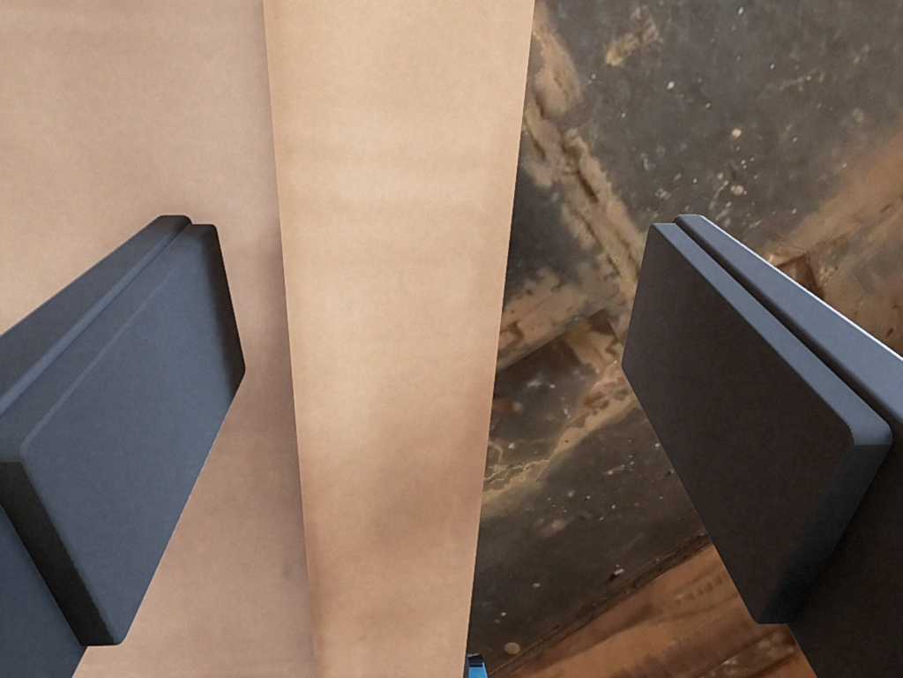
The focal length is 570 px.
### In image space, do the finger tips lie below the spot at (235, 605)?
No.

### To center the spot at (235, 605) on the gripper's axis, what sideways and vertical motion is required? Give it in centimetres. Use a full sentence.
To line the gripper up with the spot at (235, 605) in its own frame, it should move 4.8 centimetres to the left and 8.9 centimetres down.

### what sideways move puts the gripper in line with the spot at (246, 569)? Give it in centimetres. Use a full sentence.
Laterally, the spot at (246, 569) lies away from the gripper tips by 4.4 centimetres to the left.

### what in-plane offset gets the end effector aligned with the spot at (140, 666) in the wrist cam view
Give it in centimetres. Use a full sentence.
Centering the claw on the spot at (140, 666) means moving it 7.4 centimetres to the left and 10.6 centimetres down.

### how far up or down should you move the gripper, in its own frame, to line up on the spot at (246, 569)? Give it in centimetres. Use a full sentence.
For the arm to point straight at the spot at (246, 569), its up/down shift in the gripper's own frame is 7.8 centimetres down.

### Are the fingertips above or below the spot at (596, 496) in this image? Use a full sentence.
In the image, the fingertips are above the spot at (596, 496).

